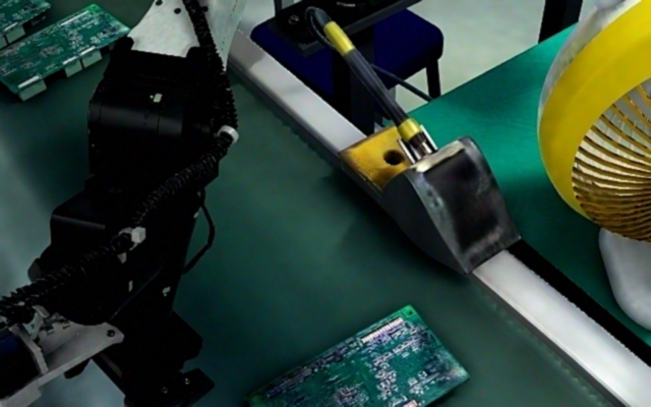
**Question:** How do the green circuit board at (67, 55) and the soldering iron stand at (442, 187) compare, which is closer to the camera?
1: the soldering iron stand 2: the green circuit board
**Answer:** 1

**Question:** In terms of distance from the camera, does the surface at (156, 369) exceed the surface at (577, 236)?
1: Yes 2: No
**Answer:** 2

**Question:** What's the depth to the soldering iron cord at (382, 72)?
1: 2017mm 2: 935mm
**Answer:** 2

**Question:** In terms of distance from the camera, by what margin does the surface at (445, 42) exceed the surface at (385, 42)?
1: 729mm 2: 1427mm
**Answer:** 1

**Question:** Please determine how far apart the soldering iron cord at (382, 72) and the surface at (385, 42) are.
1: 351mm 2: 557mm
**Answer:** 2

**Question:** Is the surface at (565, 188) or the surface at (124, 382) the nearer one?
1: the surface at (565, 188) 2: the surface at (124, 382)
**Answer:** 2

